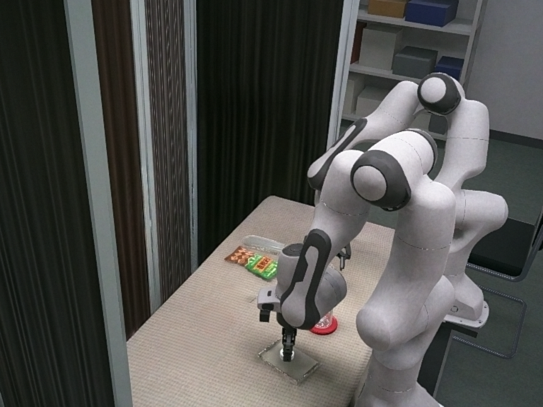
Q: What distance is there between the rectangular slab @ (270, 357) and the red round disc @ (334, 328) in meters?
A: approx. 0.22 meters
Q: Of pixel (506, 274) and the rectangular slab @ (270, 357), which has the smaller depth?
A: the rectangular slab @ (270, 357)
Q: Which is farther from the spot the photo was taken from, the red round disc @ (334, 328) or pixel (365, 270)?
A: pixel (365, 270)
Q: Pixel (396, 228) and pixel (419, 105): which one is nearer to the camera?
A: pixel (396, 228)
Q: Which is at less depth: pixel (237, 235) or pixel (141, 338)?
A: pixel (141, 338)
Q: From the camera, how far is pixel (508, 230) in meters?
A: approx. 2.69 meters
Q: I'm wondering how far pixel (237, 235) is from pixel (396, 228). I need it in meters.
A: approx. 1.01 meters
